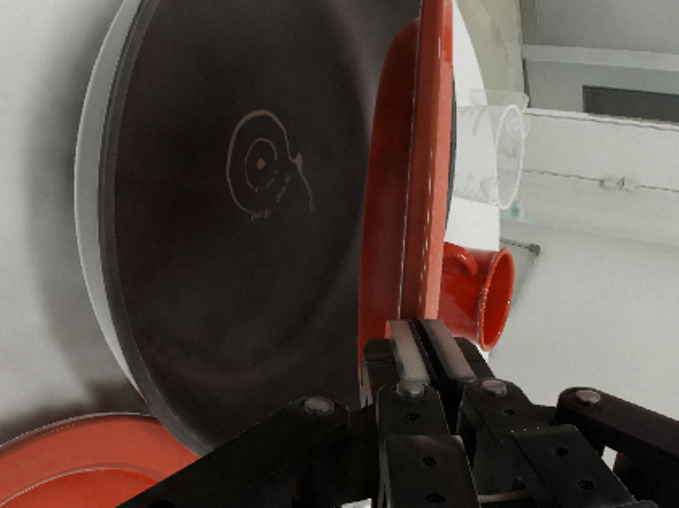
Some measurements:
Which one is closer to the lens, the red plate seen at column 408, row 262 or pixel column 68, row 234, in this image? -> Comparing the red plate seen at column 408, row 262 and pixel column 68, row 234, the smaller distance from the camera belongs to the red plate seen at column 408, row 262.
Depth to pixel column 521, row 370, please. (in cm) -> In this image, the depth of pixel column 521, row 370 is roughly 138.6 cm.
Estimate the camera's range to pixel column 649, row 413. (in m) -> The camera is separated from pixel column 649, row 413 by 0.113 m.
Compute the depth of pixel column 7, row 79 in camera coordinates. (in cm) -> From the lens, pixel column 7, row 79 is about 21.5 cm away.
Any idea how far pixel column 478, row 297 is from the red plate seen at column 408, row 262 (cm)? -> Between pixel column 478, row 297 and the red plate seen at column 408, row 262, the distance is 36.3 cm.
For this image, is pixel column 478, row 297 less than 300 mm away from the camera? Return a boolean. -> false
